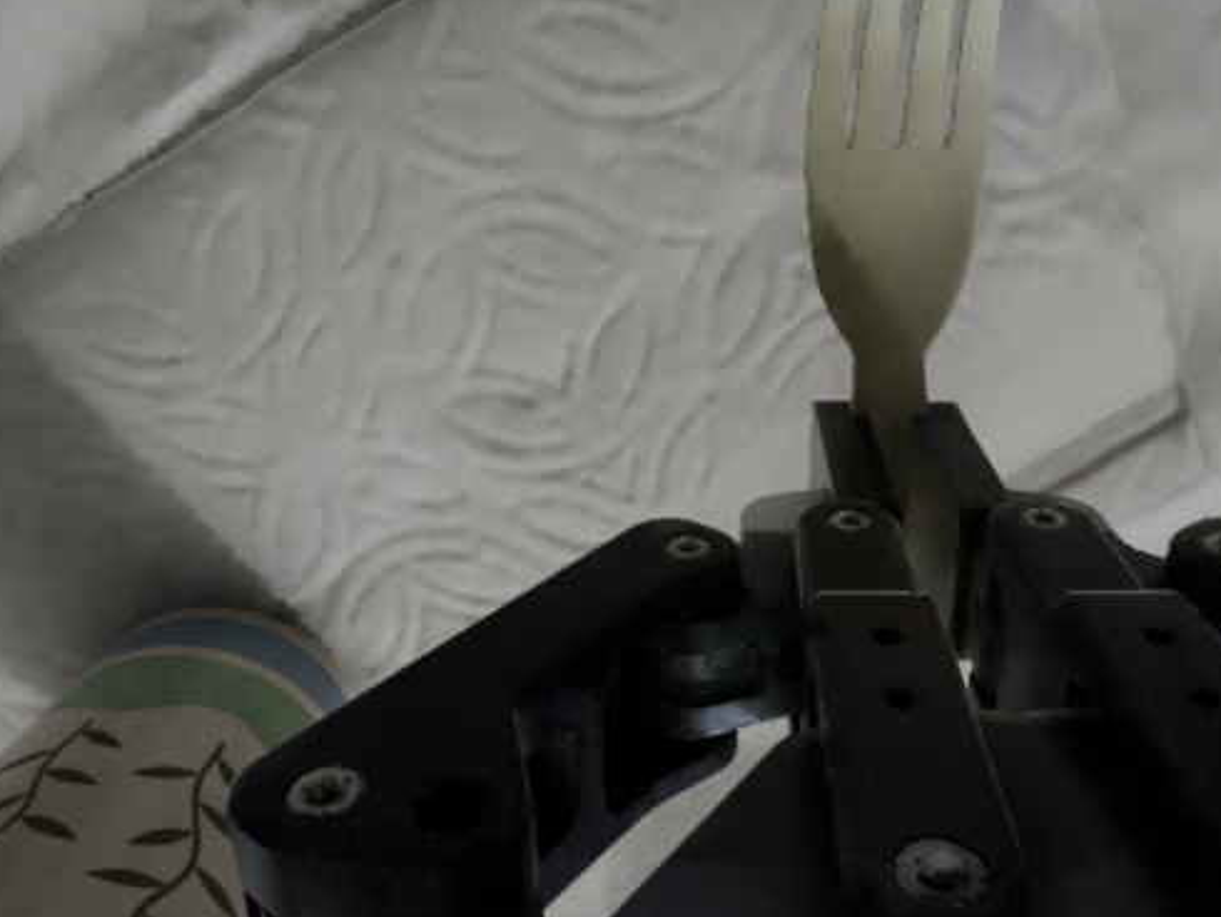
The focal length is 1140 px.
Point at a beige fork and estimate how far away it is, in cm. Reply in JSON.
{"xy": [870, 262], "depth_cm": 16.0}
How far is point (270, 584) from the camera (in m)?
0.25
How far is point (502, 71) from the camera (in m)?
0.20
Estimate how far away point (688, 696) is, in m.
0.12
